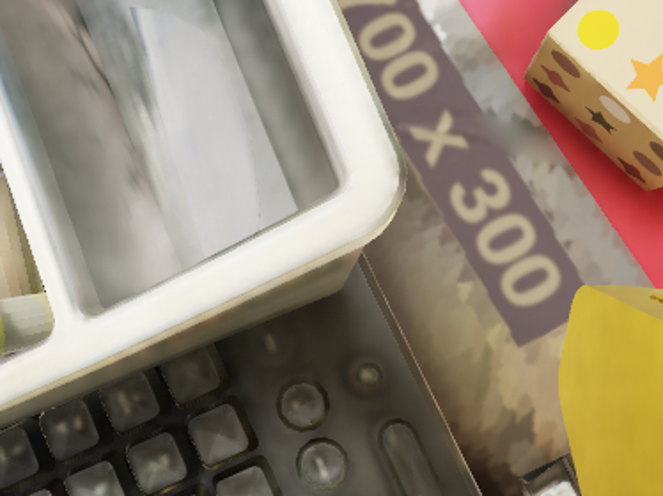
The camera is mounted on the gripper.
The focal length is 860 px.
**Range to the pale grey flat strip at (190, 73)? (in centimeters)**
The pale grey flat strip at (190, 73) sits about 25 cm away.

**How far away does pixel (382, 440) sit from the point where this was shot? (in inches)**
The camera is 10 in from pixel (382, 440).

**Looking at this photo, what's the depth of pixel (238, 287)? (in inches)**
4 in from the camera.

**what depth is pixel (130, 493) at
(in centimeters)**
That's 24 cm.

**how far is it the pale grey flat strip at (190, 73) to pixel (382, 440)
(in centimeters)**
About 12 cm.

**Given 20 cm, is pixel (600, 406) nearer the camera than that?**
yes

